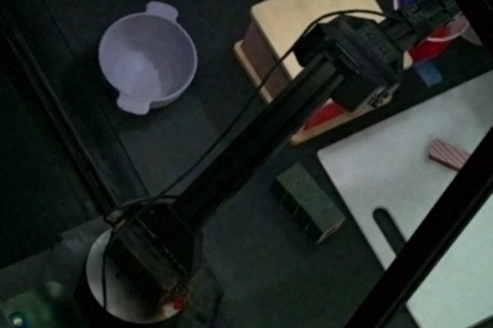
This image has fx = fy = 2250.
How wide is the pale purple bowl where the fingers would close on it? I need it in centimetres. about 12 cm
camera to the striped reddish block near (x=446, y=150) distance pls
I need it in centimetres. about 275 cm
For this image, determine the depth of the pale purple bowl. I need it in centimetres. about 275 cm
